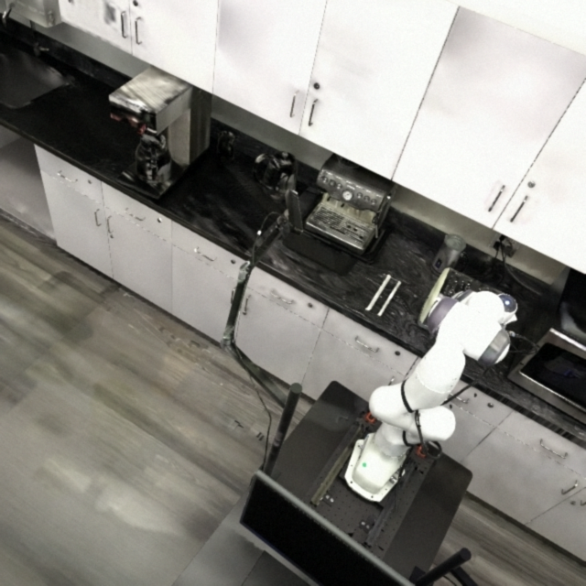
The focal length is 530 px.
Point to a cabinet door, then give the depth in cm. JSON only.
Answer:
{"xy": [527, 487], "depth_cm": 234.3}

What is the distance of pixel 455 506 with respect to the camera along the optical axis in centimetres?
181.8

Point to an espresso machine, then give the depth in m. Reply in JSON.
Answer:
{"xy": [346, 189], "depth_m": 2.197}

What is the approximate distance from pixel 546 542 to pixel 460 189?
1.844 metres

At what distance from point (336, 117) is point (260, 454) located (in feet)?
5.324

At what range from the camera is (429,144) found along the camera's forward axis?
1.874m

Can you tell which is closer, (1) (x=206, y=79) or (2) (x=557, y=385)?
(2) (x=557, y=385)

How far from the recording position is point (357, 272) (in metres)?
2.343

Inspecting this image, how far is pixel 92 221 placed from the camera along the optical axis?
2.767 meters

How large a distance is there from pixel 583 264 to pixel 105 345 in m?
2.296

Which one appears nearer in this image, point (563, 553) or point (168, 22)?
point (168, 22)

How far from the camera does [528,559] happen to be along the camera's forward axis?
2.539m

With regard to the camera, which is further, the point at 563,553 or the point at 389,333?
the point at 563,553

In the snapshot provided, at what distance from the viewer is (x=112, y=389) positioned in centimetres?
272.6

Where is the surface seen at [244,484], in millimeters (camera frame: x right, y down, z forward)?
(-232, 909, 2534)

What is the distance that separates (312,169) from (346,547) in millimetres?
1797

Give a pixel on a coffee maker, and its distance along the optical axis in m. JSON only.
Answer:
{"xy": [169, 116], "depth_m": 2.188}

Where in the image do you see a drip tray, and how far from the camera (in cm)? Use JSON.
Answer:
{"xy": [346, 243], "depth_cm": 235.6}

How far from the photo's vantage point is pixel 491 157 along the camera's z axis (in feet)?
5.883

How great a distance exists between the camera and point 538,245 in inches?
75.14

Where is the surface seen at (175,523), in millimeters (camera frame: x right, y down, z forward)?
(-522, 1022, 2373)
